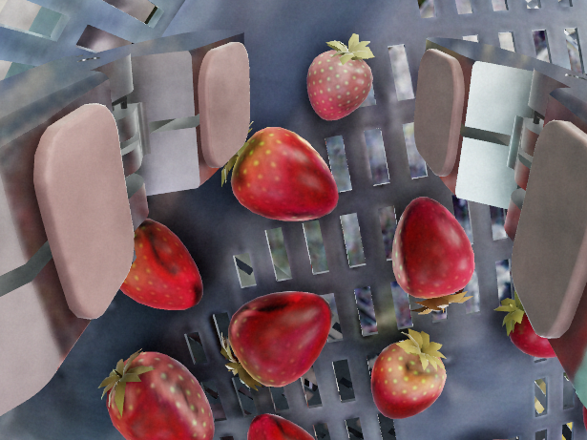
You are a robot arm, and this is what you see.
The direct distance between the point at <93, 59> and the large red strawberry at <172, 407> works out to 12.4 cm.
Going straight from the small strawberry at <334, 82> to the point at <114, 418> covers 14.6 cm.
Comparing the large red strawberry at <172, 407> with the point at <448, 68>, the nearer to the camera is the point at <448, 68>.
